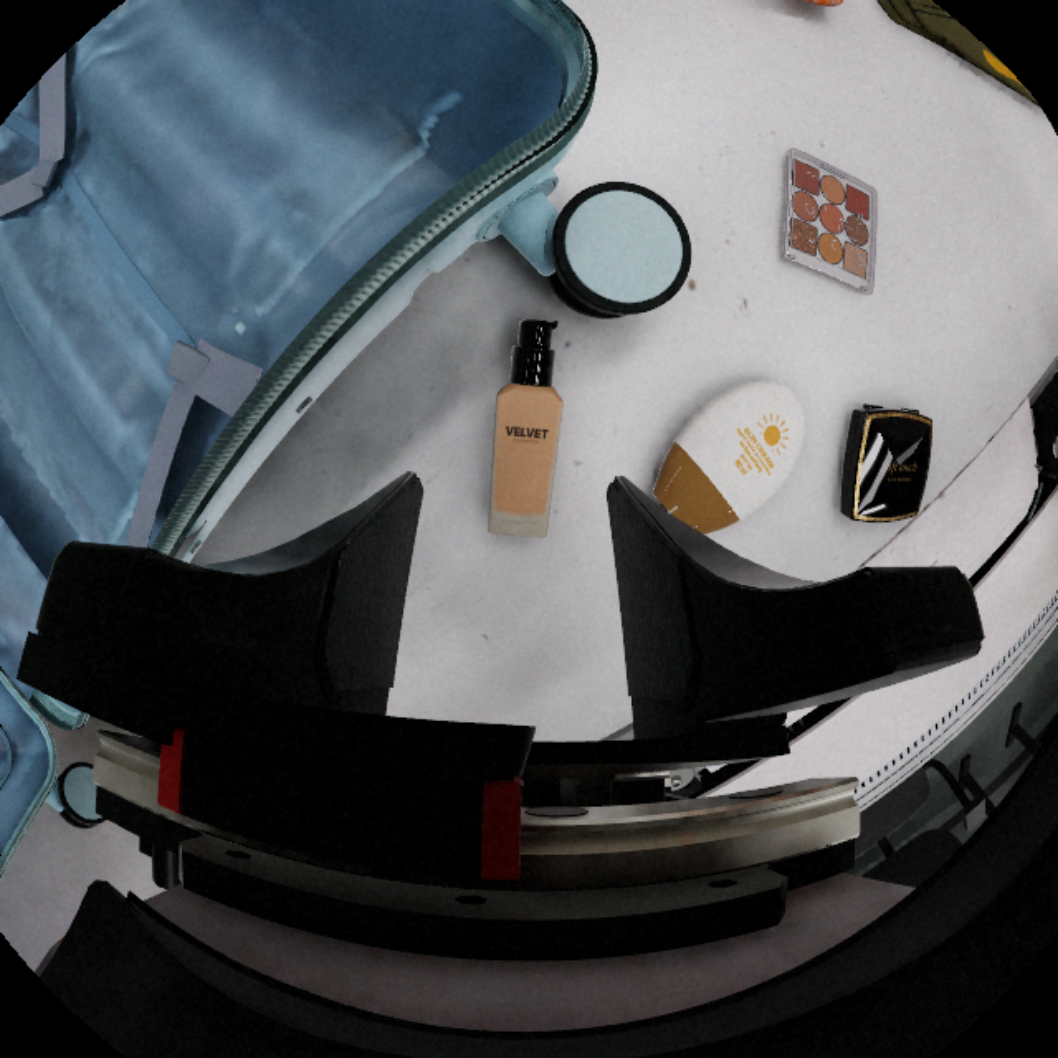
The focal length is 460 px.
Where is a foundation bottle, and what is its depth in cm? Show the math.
Pixel: (539, 422)
Edges: (517, 535), (534, 347)
Span in the image = √((534 - 517)² + (535 - 347)²) = 189 px
Physical span ≈ 8.4 cm
Depth = focal length × physical span / span in the image = 460 × 8.4 / 189 = 20.4 cm
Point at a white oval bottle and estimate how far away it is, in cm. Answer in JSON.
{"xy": [761, 422], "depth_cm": 19.6}
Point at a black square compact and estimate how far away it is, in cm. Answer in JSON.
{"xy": [878, 481], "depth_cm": 21.1}
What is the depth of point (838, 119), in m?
0.147
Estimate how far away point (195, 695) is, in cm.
2.9
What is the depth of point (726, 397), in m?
0.198
